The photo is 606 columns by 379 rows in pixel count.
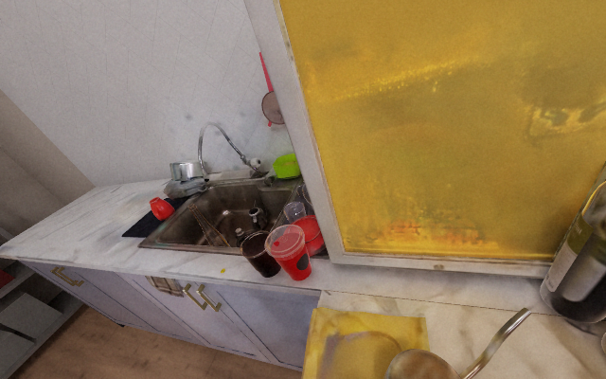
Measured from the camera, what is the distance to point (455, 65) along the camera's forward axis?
0.803 ft

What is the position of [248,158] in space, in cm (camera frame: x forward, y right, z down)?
(110.6, -27.4, -15.5)

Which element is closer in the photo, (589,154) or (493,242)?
(589,154)

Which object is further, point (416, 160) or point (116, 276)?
point (116, 276)

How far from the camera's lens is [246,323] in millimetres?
816

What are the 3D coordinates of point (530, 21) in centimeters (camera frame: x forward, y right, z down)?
(21.0, 21.8, -16.1)

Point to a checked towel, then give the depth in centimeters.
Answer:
[159,283], 75.6 centimeters

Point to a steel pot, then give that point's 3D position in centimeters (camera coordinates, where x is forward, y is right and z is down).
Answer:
[182, 167], at (106.7, -58.6, -10.8)

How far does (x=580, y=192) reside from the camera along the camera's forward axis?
0.290 m

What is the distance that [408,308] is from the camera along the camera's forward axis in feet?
1.365

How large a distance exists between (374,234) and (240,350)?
1.065 metres

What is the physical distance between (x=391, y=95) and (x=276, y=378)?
1341 mm

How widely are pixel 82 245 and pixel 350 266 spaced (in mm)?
1178

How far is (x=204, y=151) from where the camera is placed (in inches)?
45.34

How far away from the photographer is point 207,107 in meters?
0.988

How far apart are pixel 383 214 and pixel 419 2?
0.295 metres

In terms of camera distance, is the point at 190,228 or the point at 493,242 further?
the point at 190,228

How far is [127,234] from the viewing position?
36.97 inches

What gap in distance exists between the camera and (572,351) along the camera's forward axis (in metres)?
0.314
